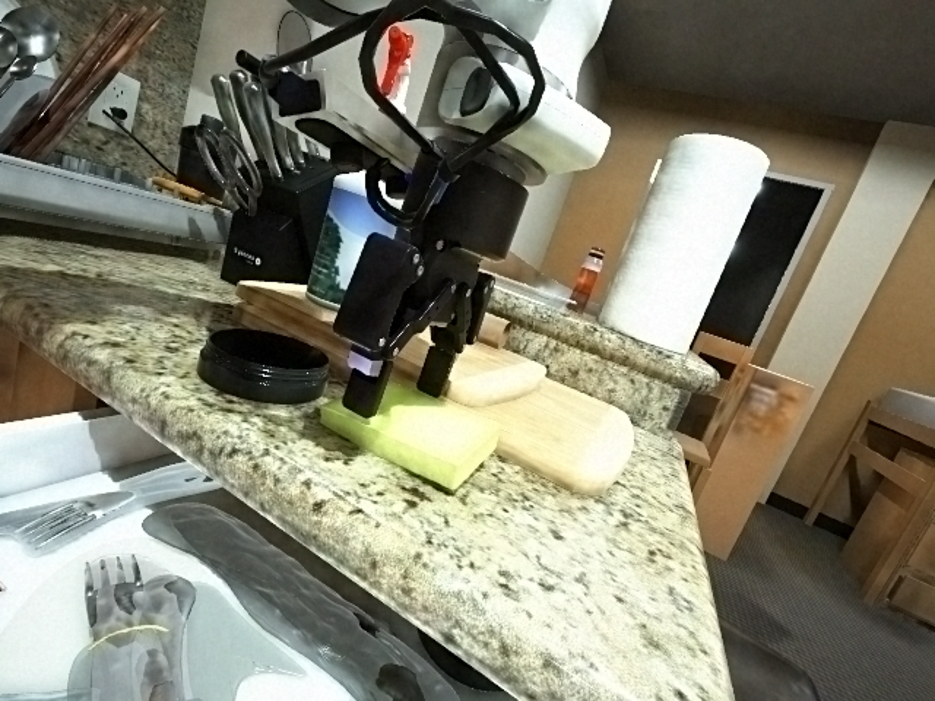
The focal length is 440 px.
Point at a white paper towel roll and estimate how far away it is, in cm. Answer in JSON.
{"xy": [709, 173], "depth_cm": 56.9}
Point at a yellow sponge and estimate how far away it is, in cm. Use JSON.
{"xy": [403, 418], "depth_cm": 31.3}
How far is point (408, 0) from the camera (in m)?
0.14
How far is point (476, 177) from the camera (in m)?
0.25
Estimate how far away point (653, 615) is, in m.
0.23
